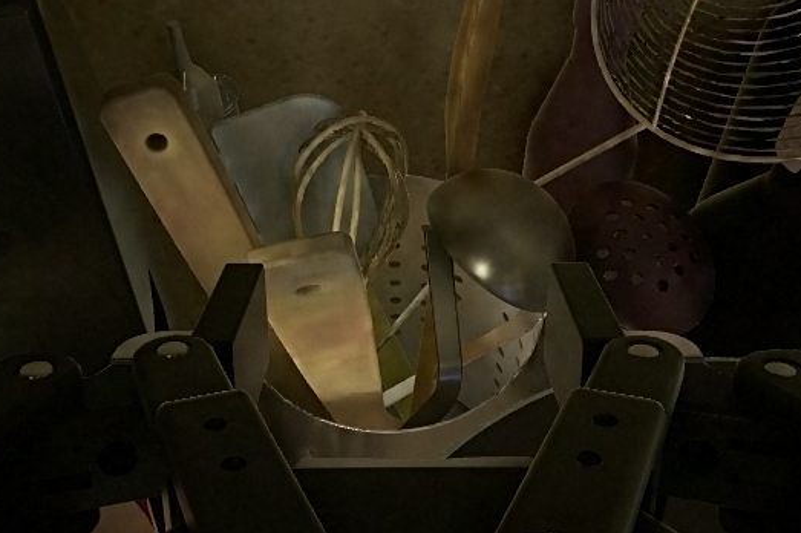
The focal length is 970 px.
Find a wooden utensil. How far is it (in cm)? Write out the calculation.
Position in the image: (213, 224)
Endpoints: (148, 199), (218, 157)
Span in the image = √((218 - 148)² + (199 - 157)²) = 82 px
Real span ≈ 2.6 cm
Distance from the camera = focal length · real span / span in the image = 970 · 2.6 / 82 = 30.8 cm
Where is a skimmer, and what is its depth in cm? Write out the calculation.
Position in the image: (677, 311)
Endpoints: (597, 185), (694, 325)
Span in the image = √((694 - 597)² + (325 - 185)²) = 170 px
Real span ≈ 6.5 cm
Distance from the camera = focal length · real span / span in the image = 970 · 6.5 / 170 = 37.1 cm
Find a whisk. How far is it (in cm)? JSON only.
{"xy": [397, 187], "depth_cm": 35.0}
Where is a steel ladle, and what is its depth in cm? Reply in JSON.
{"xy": [496, 230], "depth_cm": 31.2}
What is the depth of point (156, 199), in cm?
31.0
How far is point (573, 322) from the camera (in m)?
0.159
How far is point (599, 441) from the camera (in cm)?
10.9
